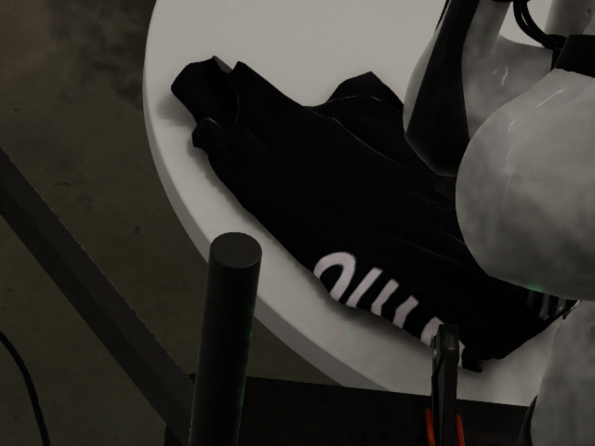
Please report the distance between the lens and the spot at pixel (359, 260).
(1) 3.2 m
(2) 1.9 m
2
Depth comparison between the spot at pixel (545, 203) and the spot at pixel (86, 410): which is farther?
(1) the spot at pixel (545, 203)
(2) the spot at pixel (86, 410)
2
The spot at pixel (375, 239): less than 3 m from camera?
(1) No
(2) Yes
2
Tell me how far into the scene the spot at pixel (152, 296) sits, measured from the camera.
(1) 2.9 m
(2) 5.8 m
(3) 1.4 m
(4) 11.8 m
1
